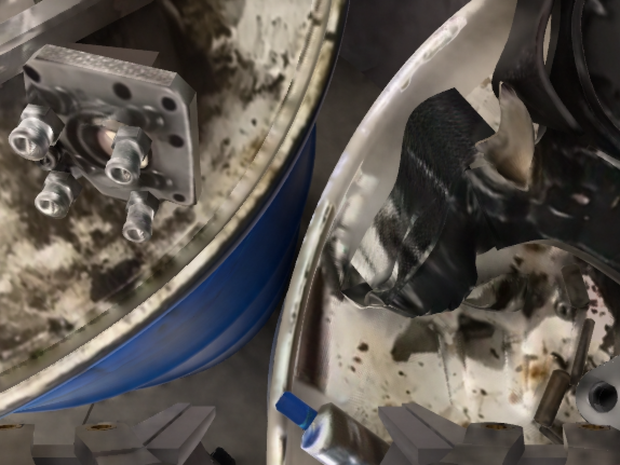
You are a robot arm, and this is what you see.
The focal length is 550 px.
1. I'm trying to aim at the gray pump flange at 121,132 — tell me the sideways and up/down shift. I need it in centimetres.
left by 6.9 centimetres; up by 11.1 centimetres
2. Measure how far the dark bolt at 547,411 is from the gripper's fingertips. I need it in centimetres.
around 16.0 centimetres
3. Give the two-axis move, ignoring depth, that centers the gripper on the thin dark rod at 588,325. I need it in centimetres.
right by 15.1 centimetres; up by 3.4 centimetres
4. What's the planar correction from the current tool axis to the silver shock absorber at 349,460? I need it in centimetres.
right by 2.3 centimetres; down by 2.4 centimetres
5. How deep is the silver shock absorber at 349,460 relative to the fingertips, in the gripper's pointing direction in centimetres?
around 6.9 centimetres
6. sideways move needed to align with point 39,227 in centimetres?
left by 13.4 centimetres
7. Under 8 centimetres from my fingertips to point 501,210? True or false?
false
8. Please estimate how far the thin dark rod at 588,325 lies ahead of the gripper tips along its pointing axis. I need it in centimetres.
around 10.6 centimetres
